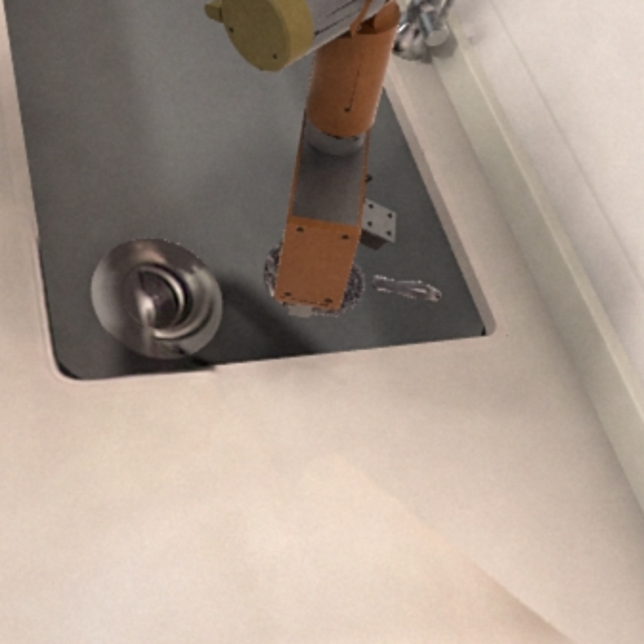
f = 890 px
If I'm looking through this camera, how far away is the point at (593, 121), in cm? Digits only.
80.8
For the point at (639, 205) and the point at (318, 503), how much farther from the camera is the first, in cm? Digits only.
10.9
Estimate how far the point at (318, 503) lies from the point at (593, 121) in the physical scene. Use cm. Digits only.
42.3
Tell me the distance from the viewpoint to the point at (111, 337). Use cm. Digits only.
88.1
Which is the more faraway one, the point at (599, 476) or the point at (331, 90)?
point at (599, 476)
